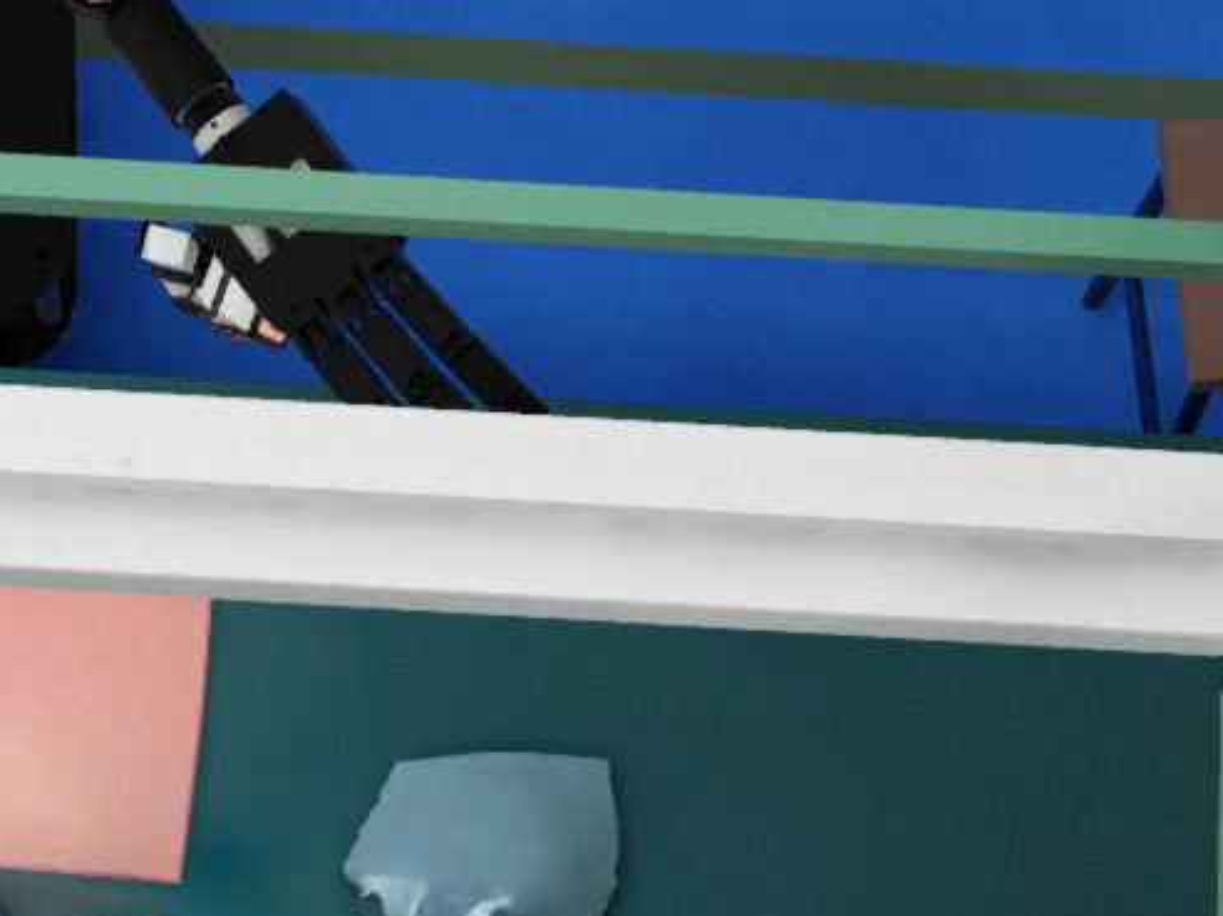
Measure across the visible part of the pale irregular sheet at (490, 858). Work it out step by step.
Physical size ≈ 20.2 cm
Endpoints: (350, 880), (617, 840)
Size in the image = √((617 − 350)² + (880 − 840)²) = 270 px
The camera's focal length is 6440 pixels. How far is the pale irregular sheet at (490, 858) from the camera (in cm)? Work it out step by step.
Depth = focal length × physical size / size in the image = 6440 × 20.2 / 270 = 481.8 cm
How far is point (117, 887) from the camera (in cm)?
482.4
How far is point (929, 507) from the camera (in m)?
3.83
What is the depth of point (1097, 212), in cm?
585.4
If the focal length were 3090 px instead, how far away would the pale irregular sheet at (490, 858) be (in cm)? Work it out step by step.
Depth = focal length × physical size / size in the image = 3090 × 20.2 / 270 = 231.2 cm
